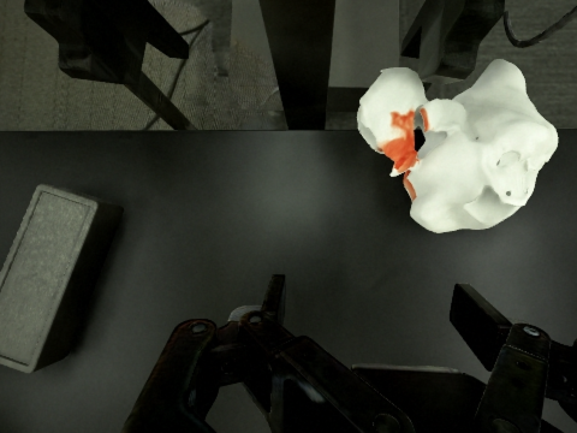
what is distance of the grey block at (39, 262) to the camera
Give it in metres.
0.217 m
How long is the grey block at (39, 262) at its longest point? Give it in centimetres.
12.6 cm
